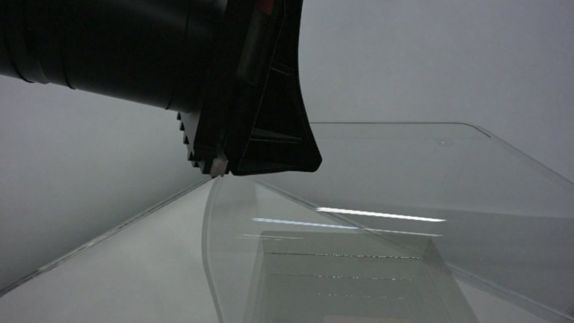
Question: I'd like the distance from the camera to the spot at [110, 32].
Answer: 0.088 m

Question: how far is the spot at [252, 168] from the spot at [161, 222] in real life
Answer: 0.562 m

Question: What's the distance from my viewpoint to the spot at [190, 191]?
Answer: 0.716 m

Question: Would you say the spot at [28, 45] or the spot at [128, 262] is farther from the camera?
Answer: The spot at [128, 262]

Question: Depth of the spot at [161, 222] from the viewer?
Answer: 0.609 m

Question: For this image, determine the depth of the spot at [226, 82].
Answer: 0.104 m

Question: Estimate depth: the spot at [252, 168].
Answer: 0.148 m

